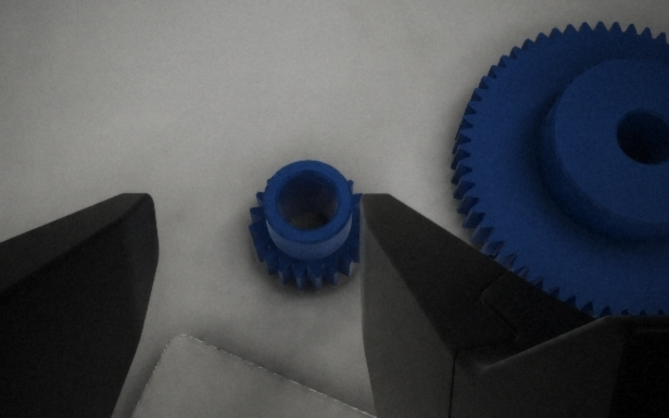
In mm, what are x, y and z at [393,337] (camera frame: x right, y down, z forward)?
(6, 13, 73)

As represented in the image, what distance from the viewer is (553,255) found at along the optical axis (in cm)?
13.0

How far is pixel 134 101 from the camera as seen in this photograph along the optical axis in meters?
0.15

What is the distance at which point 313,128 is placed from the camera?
0.15 meters

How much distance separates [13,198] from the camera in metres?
0.14

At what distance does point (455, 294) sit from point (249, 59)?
0.344ft

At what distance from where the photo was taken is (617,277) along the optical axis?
0.423 feet

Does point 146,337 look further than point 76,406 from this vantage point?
Yes

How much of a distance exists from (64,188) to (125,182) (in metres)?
0.01

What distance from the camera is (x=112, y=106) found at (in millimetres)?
150

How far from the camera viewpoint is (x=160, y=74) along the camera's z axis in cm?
15.3

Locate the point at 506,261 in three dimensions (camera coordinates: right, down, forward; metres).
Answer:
(0.033, 0.010, 0.135)

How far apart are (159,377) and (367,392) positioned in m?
0.04

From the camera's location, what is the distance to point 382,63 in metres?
0.15

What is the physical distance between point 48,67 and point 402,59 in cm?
7.7

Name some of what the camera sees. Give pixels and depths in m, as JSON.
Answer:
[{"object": "small blue gear", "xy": [324, 184], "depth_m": 0.126}]

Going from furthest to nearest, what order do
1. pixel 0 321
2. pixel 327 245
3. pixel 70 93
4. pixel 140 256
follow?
1. pixel 70 93
2. pixel 327 245
3. pixel 140 256
4. pixel 0 321
